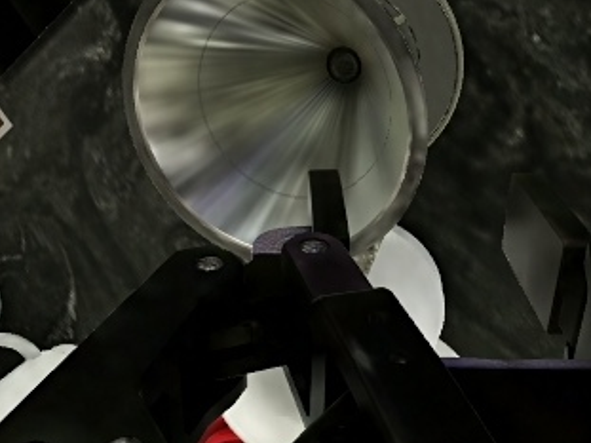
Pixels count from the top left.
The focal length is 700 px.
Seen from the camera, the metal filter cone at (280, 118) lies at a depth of 28.1 cm.
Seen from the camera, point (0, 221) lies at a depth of 43.2 cm.
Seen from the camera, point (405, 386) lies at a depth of 8.7 cm.
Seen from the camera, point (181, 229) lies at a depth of 37.2 cm.
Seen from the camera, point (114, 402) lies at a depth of 9.0 cm.
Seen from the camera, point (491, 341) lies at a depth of 32.3 cm.
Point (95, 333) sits 10.3 cm from the camera.
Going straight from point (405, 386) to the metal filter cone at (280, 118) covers 20.4 cm.
